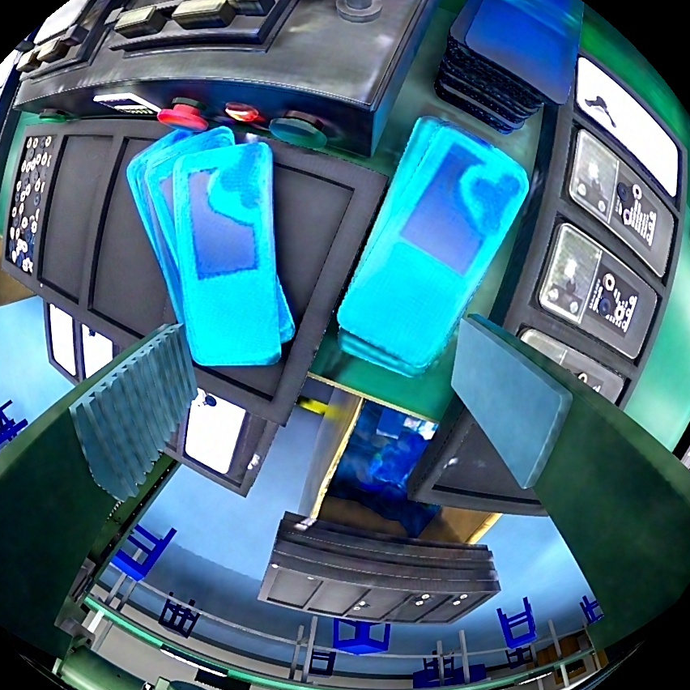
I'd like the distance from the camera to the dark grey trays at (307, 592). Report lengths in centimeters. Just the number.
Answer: 44
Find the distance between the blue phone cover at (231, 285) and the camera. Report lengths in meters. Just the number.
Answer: 0.19
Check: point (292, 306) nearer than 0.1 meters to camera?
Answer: No.
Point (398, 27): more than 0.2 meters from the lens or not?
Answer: No.
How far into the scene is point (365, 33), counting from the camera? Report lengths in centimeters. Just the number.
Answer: 9
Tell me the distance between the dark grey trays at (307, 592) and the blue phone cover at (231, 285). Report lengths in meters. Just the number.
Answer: 0.59
